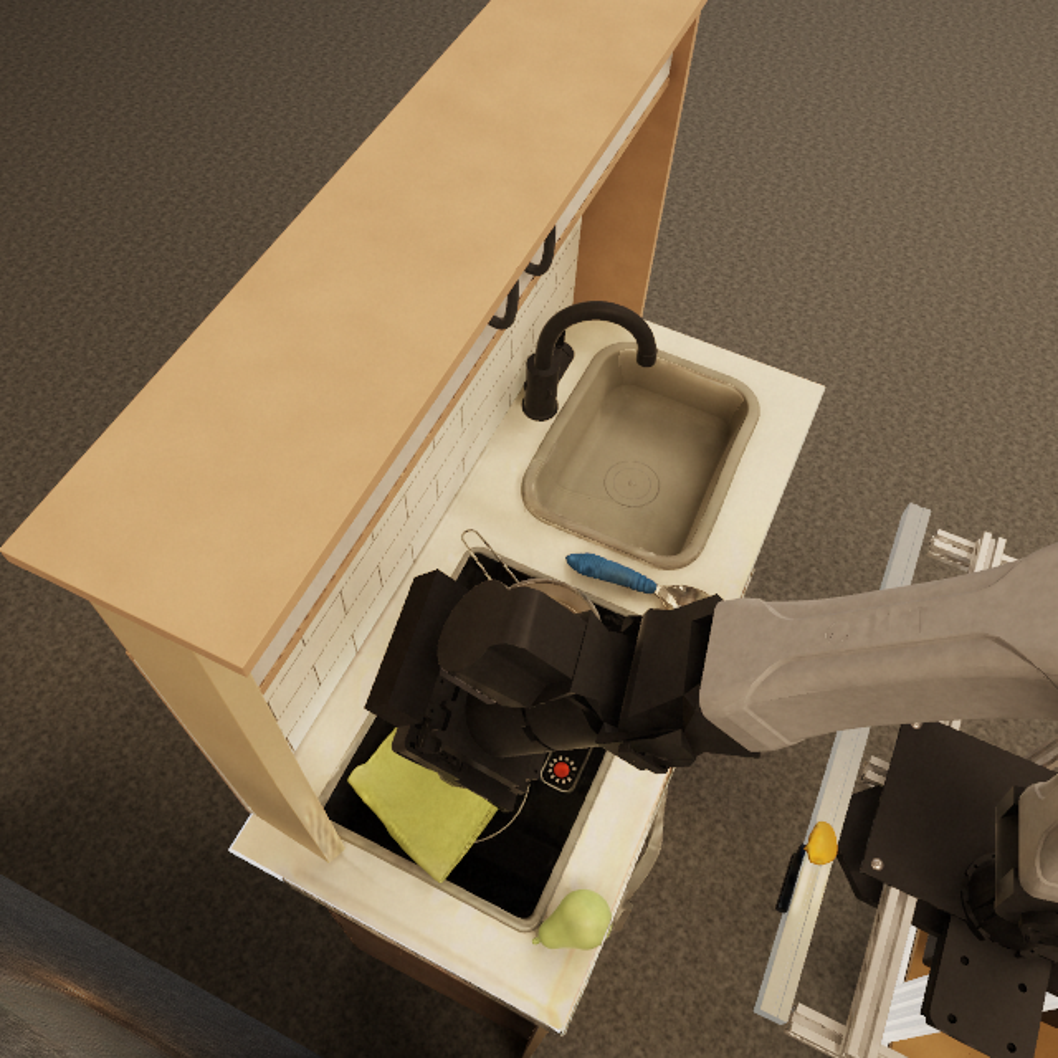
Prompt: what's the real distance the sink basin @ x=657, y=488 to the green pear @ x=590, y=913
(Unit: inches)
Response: 17.6 inches.

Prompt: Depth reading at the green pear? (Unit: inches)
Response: 26.4 inches.

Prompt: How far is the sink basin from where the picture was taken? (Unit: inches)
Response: 38.8 inches.

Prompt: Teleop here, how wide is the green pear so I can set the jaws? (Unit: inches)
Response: 1.5 inches.

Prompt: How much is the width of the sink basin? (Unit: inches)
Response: 7.0 inches.

